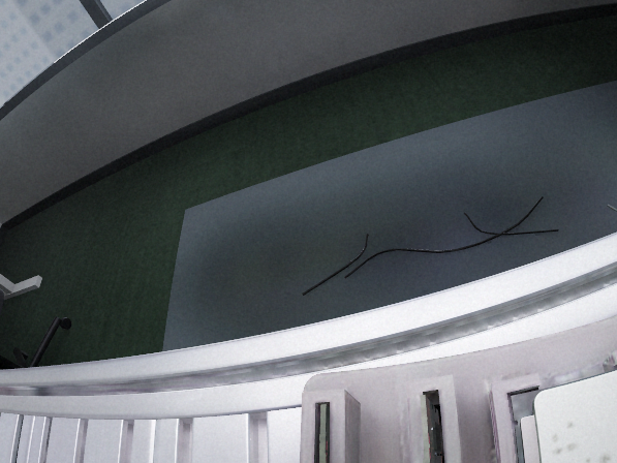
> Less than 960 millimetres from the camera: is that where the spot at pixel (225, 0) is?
No
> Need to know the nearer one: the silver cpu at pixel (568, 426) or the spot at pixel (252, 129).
silver cpu at pixel (568, 426)
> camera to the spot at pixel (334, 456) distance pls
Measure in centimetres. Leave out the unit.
10.6
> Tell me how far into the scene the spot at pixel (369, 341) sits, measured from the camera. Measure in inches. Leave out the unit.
6.3
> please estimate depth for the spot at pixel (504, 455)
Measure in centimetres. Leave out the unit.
9.6
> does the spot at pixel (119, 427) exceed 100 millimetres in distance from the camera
Yes
